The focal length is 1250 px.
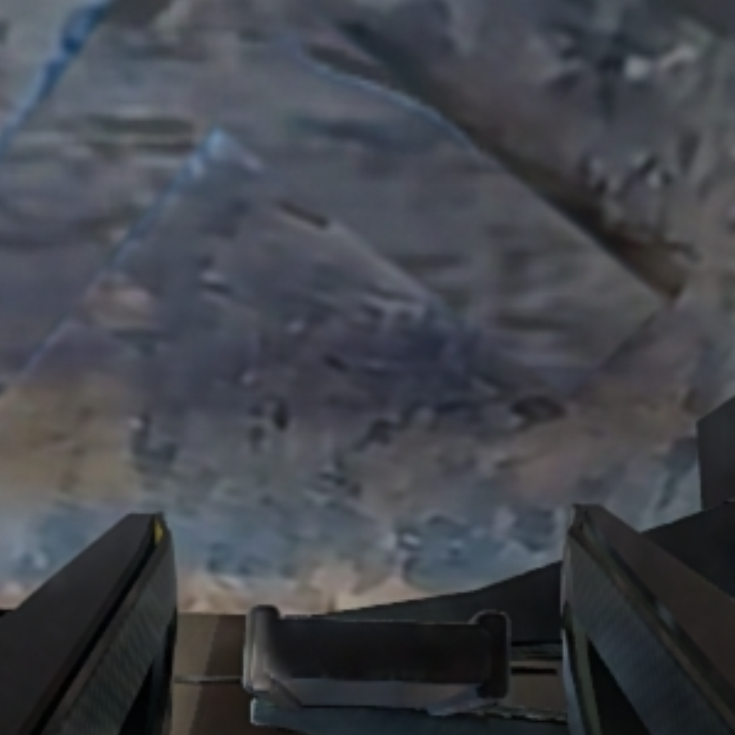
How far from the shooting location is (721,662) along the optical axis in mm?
100

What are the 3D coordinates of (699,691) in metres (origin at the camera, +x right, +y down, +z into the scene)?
(0.025, 0.024, 0.095)

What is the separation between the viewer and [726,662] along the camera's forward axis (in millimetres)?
100

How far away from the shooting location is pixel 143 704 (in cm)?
13.4

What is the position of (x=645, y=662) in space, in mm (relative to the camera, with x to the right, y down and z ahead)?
(24, 25, 108)

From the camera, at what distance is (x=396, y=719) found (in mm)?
192

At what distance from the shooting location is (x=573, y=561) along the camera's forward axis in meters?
0.133

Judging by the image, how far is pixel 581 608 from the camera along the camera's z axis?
0.130 meters

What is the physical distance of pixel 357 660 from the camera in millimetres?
121

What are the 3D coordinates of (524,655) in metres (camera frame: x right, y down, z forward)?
(0.024, 0.043, 0.191)

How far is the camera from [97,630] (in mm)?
109

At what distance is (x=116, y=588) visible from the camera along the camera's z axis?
11.8 cm
